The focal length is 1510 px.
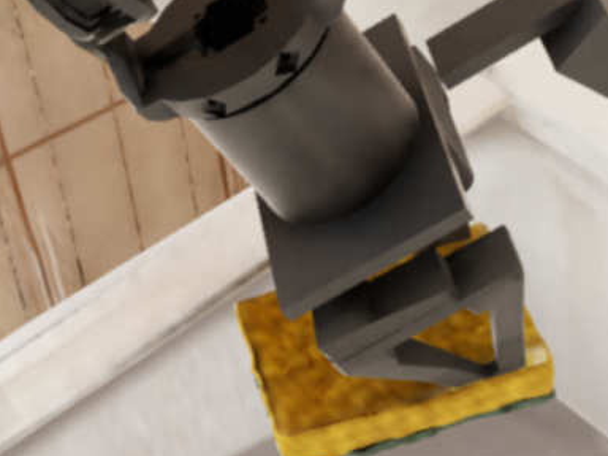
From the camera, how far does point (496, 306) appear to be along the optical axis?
0.470 meters

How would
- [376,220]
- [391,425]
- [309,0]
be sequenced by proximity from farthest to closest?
[391,425]
[376,220]
[309,0]

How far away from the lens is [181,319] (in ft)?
2.010

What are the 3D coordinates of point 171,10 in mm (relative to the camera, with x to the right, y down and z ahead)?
(-40, -67, 465)

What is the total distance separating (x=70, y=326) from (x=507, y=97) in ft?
0.709

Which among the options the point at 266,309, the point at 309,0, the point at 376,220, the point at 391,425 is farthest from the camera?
the point at 266,309

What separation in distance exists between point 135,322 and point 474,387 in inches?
6.37

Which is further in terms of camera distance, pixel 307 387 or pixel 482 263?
pixel 307 387

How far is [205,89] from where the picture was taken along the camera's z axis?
1.409 feet

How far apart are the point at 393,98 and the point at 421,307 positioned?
0.212 ft

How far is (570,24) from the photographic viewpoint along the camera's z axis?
0.452m

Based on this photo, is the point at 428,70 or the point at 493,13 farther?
the point at 428,70

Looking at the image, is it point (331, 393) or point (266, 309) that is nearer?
point (331, 393)

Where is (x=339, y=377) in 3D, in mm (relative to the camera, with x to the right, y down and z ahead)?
(12, 52, 527)

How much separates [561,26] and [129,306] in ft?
0.789

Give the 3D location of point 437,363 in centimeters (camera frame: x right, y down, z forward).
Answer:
(4.4, 4.5, 49.8)

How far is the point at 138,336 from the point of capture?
1.998 ft

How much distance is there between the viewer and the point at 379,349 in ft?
1.537

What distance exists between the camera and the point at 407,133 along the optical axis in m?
0.466

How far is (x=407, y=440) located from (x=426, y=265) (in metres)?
0.083

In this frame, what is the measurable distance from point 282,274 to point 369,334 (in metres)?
0.033

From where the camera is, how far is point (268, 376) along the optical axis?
0.534 meters

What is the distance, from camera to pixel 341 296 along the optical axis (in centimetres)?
47.3
